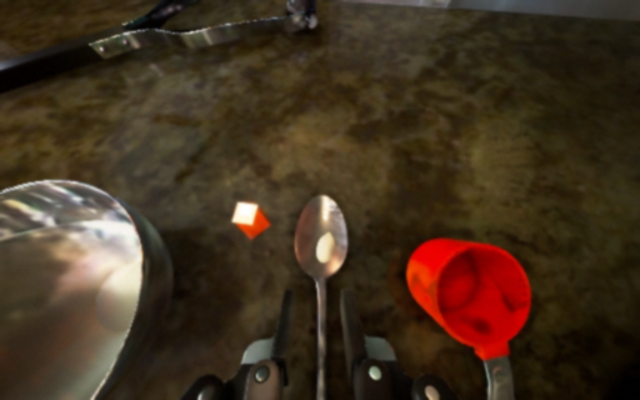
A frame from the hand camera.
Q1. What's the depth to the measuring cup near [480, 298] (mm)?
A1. 127 mm

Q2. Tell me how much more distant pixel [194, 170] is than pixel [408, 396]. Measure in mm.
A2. 104 mm

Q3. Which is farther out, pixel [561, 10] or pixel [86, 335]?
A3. Pixel [561, 10]

